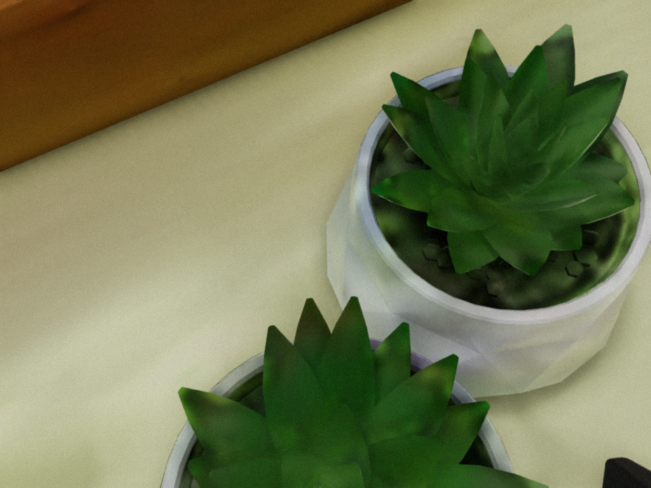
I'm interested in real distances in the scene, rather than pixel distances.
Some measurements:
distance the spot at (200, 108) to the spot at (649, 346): 13 centimeters.
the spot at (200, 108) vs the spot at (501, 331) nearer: The spot at (501, 331).
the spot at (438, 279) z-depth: 13 centimeters.
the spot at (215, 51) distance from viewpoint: 18 centimeters.
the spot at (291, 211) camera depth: 18 centimeters.
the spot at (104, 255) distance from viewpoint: 17 centimeters.
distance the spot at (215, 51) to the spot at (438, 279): 9 centimeters.
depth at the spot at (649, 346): 16 centimeters.
